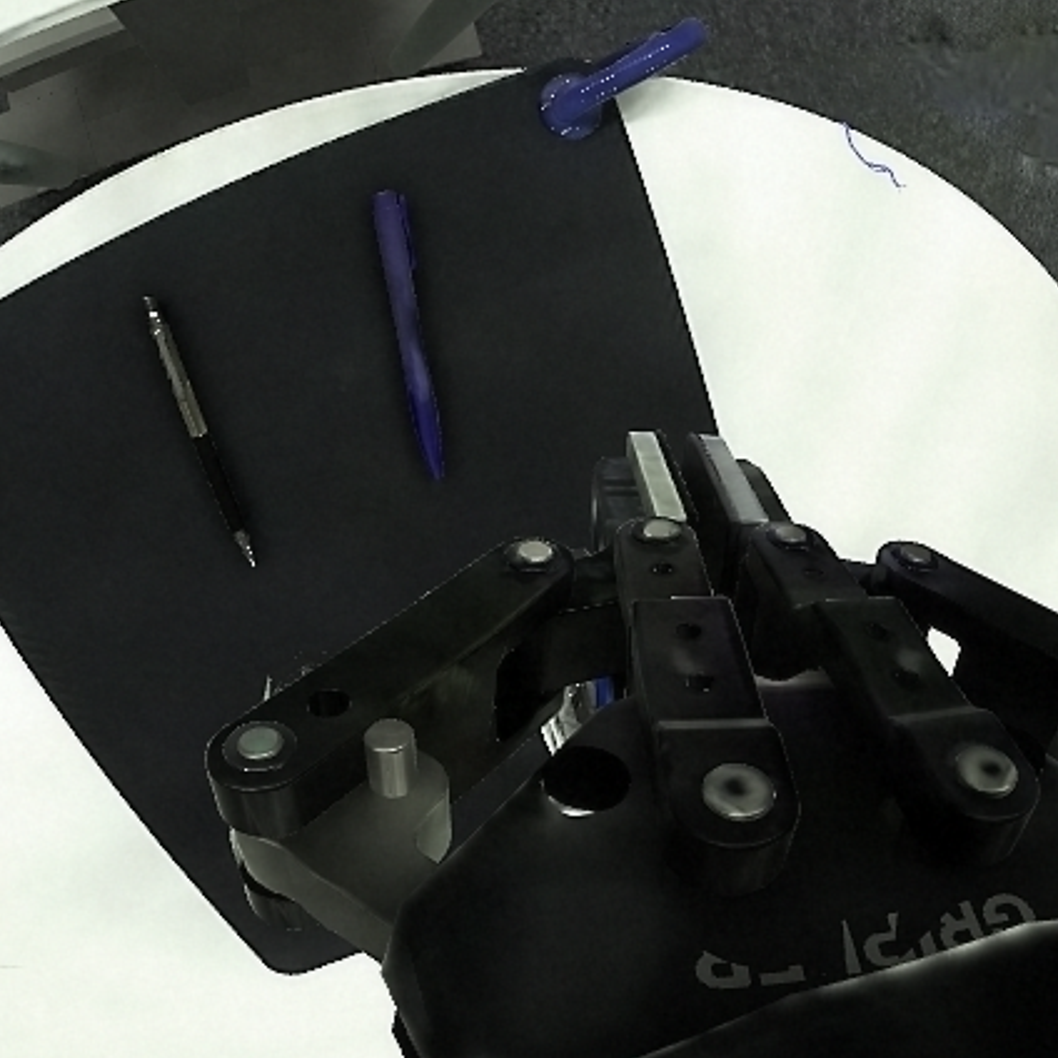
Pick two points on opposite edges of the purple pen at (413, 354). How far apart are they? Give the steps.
Actual size ≈ 13.2 cm
Edge pixels: (387, 192), (435, 481)
Size in pixels = √((435 − 387)² + (481 − 192)²) = 293 px
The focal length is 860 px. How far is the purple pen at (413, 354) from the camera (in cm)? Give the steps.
Depth = focal length × actual size ÷ size in pixels = 860 × 13.2 ÷ 293 = 38.7 cm
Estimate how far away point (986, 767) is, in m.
0.07
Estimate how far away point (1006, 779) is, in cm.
6.6
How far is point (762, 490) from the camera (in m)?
0.15
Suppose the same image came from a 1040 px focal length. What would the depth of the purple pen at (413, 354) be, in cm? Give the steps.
Depth = focal length × actual size ÷ size in pixels = 1040 × 13.2 ÷ 293 = 46.9 cm
